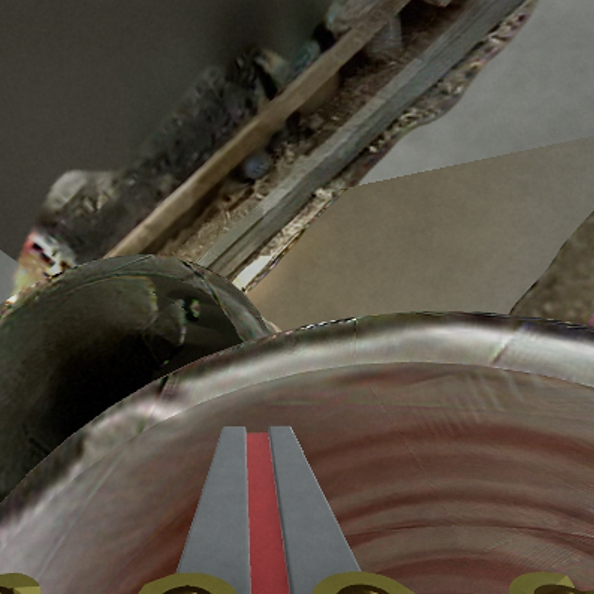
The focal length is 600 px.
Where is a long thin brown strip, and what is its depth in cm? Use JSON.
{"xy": [320, 77], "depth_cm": 146.3}
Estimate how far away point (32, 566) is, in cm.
16.9
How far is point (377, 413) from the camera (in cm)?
15.1
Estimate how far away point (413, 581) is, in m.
0.217
